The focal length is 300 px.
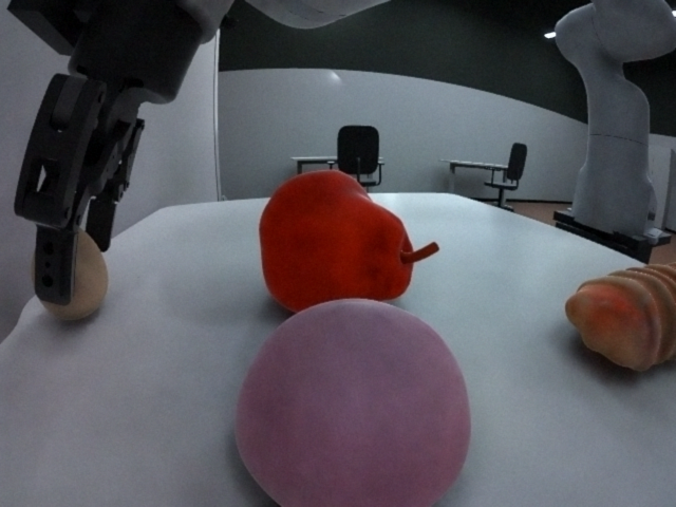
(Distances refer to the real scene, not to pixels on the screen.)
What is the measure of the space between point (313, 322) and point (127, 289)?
0.611ft

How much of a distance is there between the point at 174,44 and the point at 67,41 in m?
0.09

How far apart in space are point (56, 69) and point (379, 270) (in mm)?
341

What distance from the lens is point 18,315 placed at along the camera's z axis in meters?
0.14

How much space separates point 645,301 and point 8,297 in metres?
0.38

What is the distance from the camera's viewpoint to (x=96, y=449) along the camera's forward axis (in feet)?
0.21

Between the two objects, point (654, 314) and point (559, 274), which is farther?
point (559, 274)

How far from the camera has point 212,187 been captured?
1029mm

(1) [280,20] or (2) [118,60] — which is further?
(1) [280,20]

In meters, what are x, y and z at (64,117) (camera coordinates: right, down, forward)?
(-0.102, -0.051, 0.073)

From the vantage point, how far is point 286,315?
160 mm

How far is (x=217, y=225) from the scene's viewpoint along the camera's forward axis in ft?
1.17

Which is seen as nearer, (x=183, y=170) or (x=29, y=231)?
(x=29, y=231)

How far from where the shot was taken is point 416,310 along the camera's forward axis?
165 mm

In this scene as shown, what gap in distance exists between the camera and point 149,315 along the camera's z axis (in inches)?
6.00

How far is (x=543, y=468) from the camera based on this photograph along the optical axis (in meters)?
0.06

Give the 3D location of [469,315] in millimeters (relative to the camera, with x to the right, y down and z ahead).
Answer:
(74, 35, 157)
